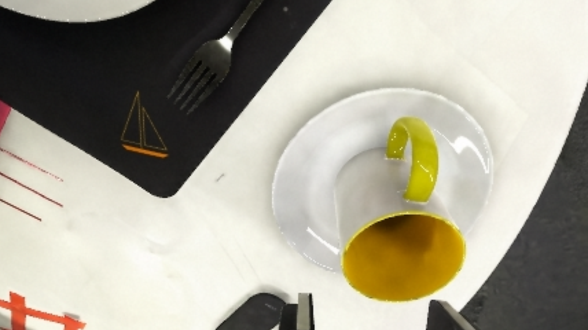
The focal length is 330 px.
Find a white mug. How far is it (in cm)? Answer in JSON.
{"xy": [397, 219], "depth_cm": 30.6}
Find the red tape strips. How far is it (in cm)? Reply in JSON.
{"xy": [14, 304], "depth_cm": 41.7}
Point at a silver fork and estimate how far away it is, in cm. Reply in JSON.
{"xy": [213, 54], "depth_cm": 23.9}
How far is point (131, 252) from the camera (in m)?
0.36
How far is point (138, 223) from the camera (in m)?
0.34
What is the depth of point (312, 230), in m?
0.32
